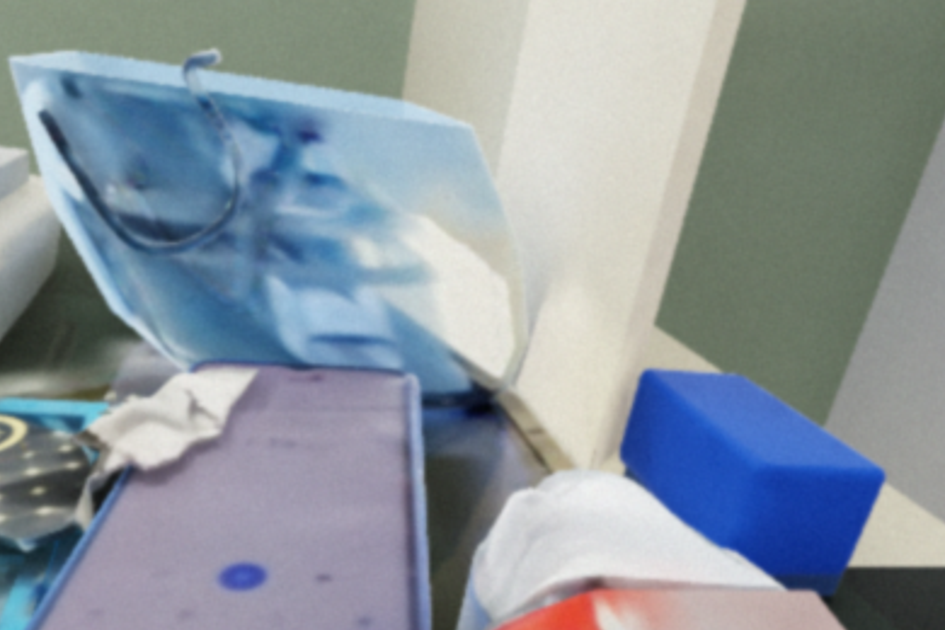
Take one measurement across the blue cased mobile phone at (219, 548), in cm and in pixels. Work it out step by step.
Real span ≈ 8.0 cm
Edges: (77, 544), (428, 555)
Apparent span = √((428 - 77)² + (555 - 544)²) = 351 px
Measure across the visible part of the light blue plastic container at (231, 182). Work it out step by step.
Real span ≈ 17.5 cm
Edges: (48, 195), (518, 243)
Apparent span = √((518 - 48)² + (243 - 195)²) = 472 px
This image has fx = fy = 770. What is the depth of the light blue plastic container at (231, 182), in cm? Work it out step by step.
Depth = focal length × real span / apparent span = 770 × 17.5 / 472 = 28.5 cm
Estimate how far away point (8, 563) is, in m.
0.202
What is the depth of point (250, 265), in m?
0.294
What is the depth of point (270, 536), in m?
0.184
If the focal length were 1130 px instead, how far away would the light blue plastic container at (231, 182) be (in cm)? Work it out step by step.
Depth = focal length × real span / apparent span = 1130 × 17.5 / 472 = 41.9 cm
